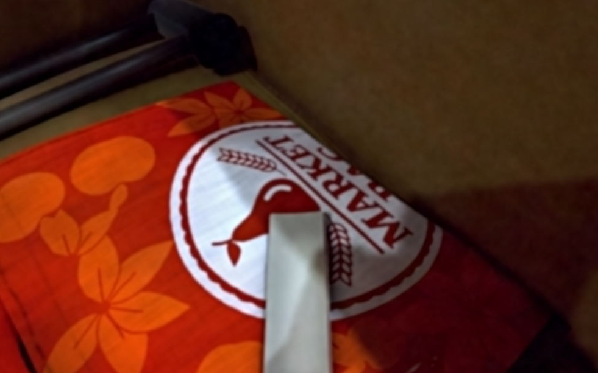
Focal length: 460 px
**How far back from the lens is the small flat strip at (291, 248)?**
9.6 inches

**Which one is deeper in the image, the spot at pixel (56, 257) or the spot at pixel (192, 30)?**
The spot at pixel (192, 30)

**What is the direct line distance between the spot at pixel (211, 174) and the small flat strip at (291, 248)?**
2.9 inches

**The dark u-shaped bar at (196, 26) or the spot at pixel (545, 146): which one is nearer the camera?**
The spot at pixel (545, 146)

